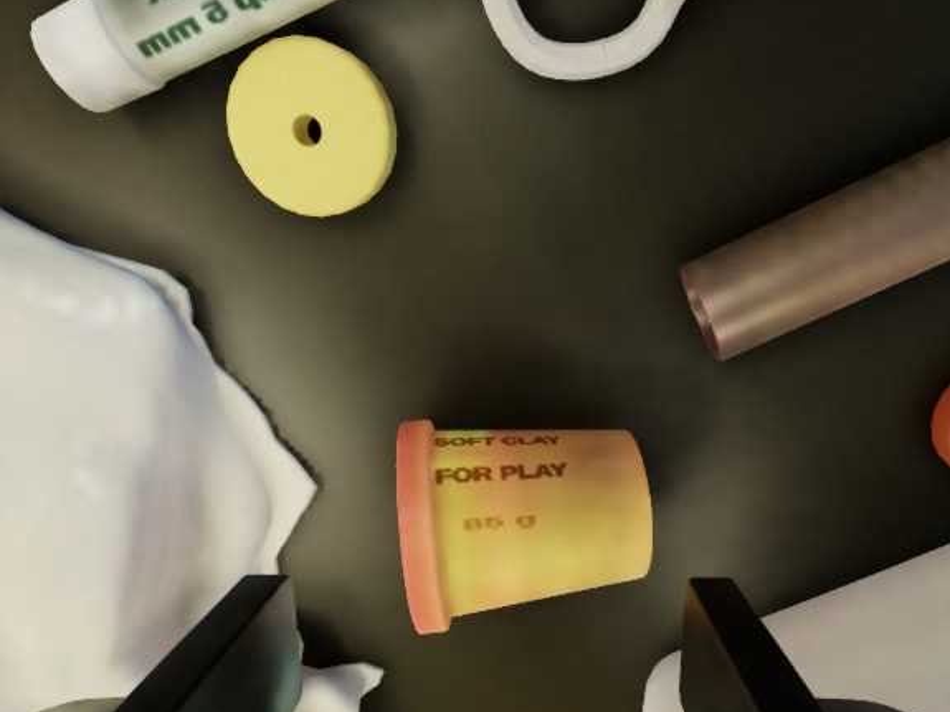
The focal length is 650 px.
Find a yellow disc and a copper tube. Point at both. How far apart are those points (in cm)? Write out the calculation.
Yellow disc: pixel (357, 166), depth ≈ 14.4 cm
Copper tube: pixel (808, 271), depth ≈ 13.9 cm
Gap across the image ≈ 10.0 cm
Depth gap = 14.4 - 13.9 = 0.5 cm
Total distance = √(gap across the image² + depth gap²) = √(10.0² + 0.5²) = 10.0 cm
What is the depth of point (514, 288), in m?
0.166
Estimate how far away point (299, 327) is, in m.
0.170
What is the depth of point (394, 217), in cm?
15.9
